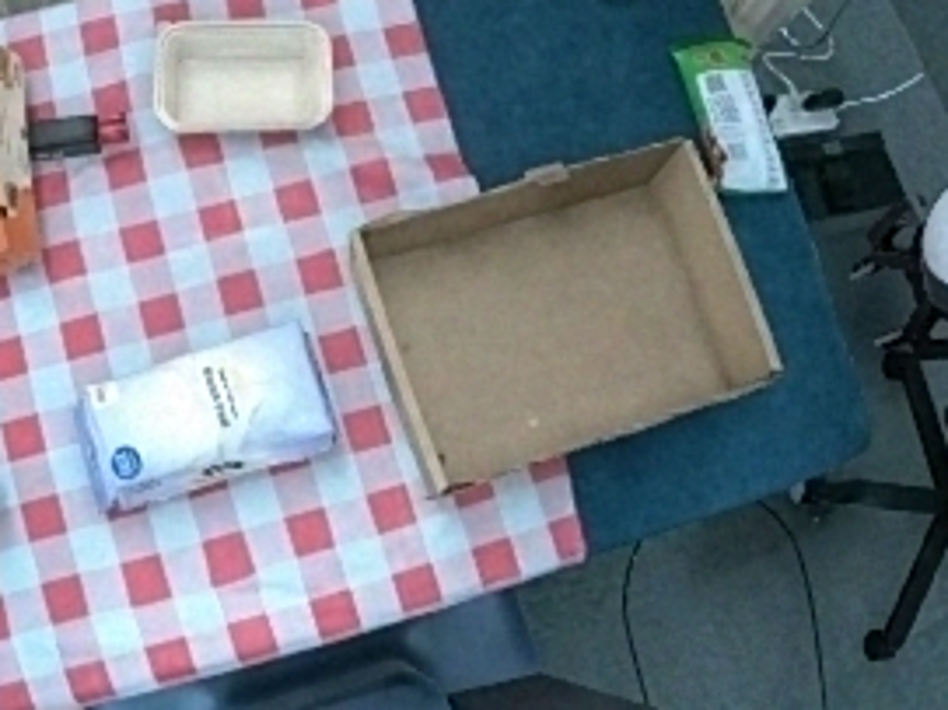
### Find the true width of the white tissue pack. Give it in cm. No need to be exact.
About 12 cm

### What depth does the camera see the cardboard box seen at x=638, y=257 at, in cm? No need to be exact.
About 105 cm

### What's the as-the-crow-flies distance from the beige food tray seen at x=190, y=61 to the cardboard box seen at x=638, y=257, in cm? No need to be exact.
About 52 cm

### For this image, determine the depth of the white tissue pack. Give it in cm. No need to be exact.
About 83 cm

